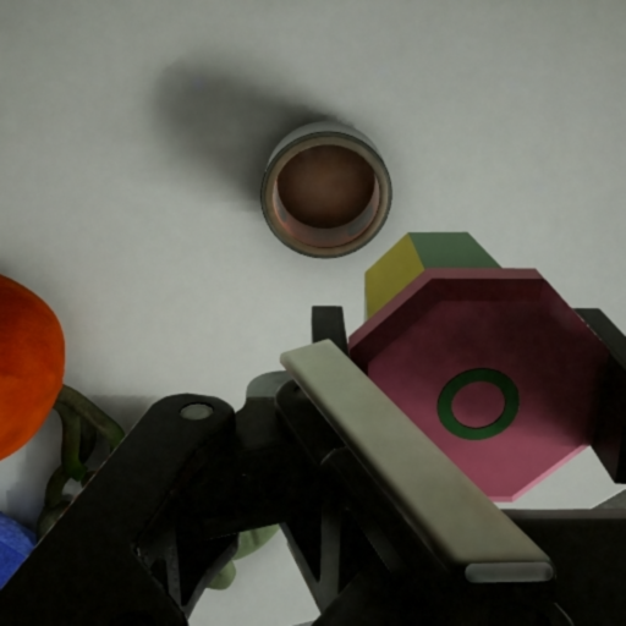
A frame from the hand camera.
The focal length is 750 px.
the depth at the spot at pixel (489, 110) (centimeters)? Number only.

27.9

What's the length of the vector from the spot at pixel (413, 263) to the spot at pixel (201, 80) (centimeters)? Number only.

14.8

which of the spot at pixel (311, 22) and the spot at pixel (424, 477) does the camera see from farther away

spot at pixel (311, 22)

